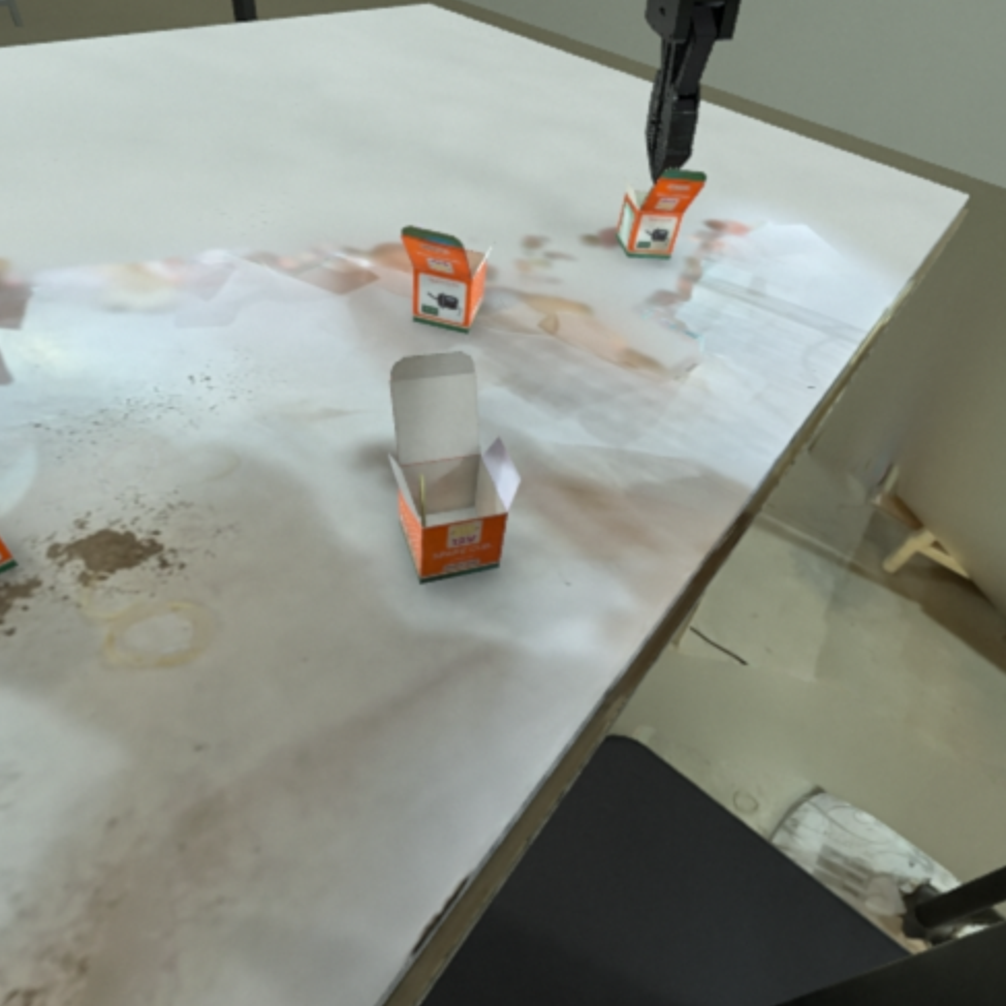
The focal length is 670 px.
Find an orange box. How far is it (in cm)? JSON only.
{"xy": [422, 430], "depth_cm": 36.9}
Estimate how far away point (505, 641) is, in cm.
36.3
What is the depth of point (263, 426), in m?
0.448
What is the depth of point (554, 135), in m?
0.915
